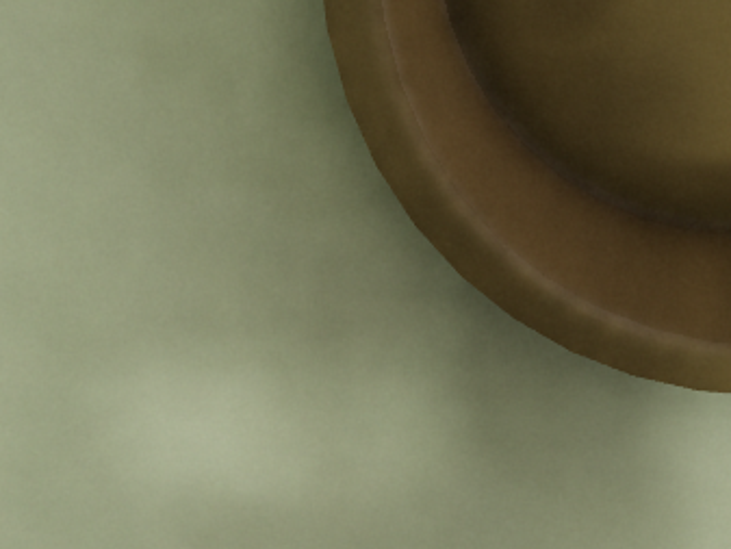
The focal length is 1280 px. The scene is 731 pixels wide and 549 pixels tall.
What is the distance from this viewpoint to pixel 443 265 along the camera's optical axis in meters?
0.175

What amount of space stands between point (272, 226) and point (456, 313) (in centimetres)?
2.8

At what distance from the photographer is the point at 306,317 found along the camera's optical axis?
7.06 inches

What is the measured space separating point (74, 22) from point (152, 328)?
43mm

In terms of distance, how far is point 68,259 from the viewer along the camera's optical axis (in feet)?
0.587

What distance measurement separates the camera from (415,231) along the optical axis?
17.3 centimetres

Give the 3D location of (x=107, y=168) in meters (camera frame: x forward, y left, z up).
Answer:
(0.173, 0.034, 0.014)

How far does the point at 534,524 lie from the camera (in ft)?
0.620

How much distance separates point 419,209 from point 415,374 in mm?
46

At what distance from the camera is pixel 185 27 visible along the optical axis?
165 millimetres

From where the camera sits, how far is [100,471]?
0.628 feet

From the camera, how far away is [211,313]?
18.0 cm

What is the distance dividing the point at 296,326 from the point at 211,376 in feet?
0.049

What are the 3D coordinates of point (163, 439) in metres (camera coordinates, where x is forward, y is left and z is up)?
(0.188, 0.030, -0.024)

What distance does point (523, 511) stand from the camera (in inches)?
7.41

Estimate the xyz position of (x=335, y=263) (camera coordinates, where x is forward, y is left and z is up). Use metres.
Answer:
(0.176, 0.004, 0.001)

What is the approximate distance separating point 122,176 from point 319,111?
28mm
